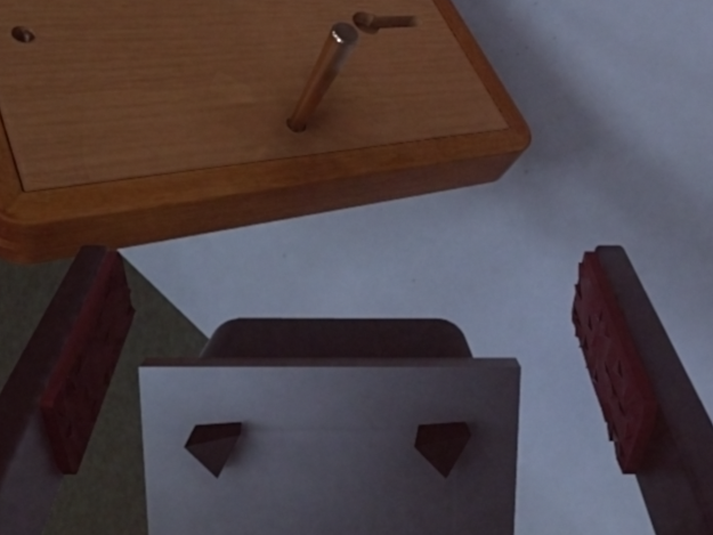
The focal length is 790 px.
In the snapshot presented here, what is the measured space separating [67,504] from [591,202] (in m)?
1.232

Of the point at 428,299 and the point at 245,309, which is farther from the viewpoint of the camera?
the point at 245,309

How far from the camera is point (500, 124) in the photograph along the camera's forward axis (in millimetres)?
266

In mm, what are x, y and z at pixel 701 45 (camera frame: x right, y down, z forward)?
(127, -82, 288)

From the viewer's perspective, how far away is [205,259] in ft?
1.332

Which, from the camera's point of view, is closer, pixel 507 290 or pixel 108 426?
pixel 507 290

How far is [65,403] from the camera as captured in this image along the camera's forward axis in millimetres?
122

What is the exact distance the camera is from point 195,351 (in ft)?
3.904

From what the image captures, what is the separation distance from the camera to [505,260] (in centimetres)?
32.4

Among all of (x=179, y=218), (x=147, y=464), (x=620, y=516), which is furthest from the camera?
(x=620, y=516)

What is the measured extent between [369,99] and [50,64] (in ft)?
0.307

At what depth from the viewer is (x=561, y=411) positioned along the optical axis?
310mm

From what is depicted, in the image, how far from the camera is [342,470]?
5.8 centimetres

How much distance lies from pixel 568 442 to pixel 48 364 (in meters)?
0.232

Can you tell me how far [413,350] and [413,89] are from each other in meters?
0.206

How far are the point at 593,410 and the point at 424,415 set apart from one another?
266 mm

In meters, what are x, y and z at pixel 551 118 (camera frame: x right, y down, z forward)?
(0.078, -0.060, 0.316)

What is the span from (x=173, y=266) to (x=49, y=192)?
22.8 cm

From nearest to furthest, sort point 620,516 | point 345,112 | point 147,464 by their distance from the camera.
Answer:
point 147,464 < point 345,112 < point 620,516

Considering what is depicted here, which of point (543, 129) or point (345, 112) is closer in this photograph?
point (345, 112)

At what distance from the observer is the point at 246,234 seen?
393 millimetres

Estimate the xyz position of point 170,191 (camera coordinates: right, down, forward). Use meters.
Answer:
(-0.048, -0.020, 0.203)

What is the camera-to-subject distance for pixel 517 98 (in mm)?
324
